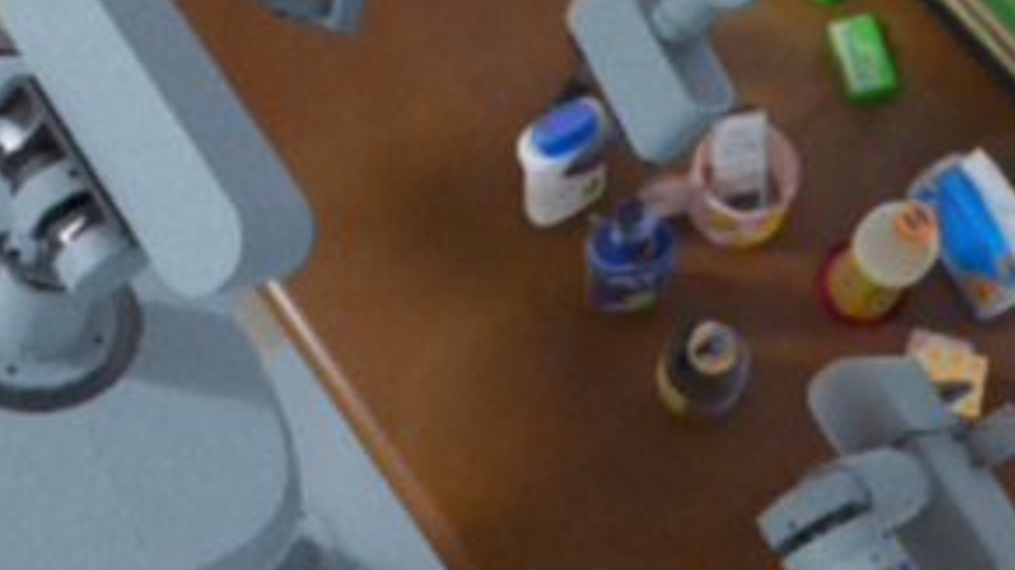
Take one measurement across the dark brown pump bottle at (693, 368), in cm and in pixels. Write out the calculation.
Actual span ≈ 7.7 cm
Endpoints: (658, 368), (748, 368)
Span in the image = 748 − 658 = 90 px
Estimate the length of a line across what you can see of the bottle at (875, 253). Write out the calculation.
Actual span ≈ 6.4 cm
Endpoints: (854, 232), (908, 286)
Span in the image = √((908 − 854)² + (286 − 232)²) = 76 px
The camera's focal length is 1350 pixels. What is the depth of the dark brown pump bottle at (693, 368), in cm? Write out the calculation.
Distance = focal length × actual span / span in the image = 1350 × 7.7 / 90 = 115.5 cm
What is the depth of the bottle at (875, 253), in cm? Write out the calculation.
Distance = focal length × actual span / span in the image = 1350 × 6.4 / 76 = 113.7 cm
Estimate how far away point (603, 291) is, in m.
1.199
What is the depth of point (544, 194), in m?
1.228
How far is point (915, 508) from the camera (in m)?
0.752
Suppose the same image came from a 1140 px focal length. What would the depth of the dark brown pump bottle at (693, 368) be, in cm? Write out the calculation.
Distance = focal length × actual span / span in the image = 1140 × 7.7 / 90 = 97.5 cm
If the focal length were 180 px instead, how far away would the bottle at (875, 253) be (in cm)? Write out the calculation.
Distance = focal length × actual span / span in the image = 180 × 6.4 / 76 = 15.2 cm
